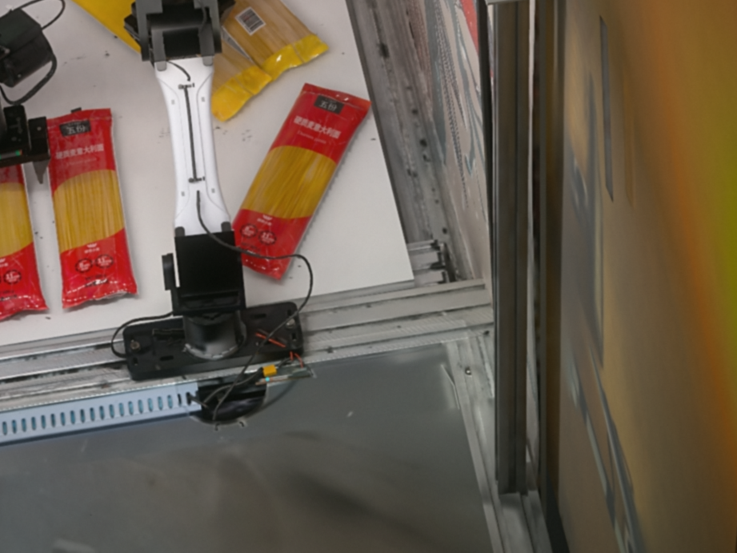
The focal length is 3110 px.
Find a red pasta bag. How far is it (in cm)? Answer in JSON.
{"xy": [100, 253], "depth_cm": 360.6}
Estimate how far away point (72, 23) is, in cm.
389.7
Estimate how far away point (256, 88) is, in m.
3.787
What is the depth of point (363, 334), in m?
3.531
